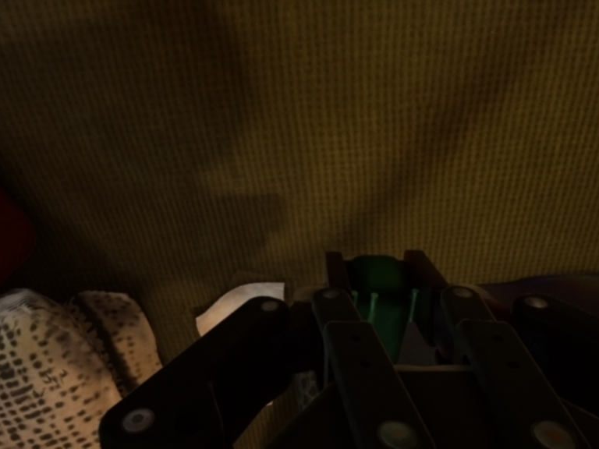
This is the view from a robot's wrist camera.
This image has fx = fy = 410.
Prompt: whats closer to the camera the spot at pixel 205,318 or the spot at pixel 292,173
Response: The spot at pixel 292,173

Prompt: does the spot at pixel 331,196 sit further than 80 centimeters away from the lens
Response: Nope

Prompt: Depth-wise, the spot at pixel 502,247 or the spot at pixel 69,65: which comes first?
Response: The spot at pixel 69,65

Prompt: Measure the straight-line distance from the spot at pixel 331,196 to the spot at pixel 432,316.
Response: 22.2 centimeters

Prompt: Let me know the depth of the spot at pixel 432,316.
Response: 13.4 centimeters

